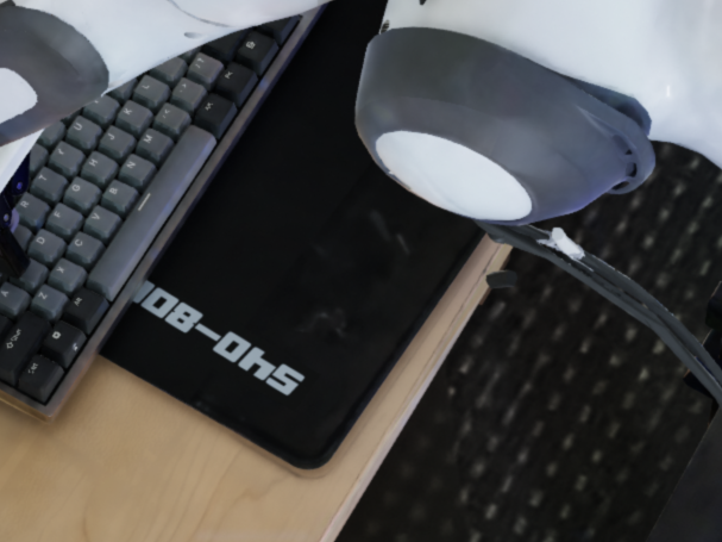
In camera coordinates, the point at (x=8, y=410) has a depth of 2.00 metres.
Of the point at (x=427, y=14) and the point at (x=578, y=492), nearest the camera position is the point at (x=427, y=14).
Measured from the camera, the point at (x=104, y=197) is 2.03 metres away.
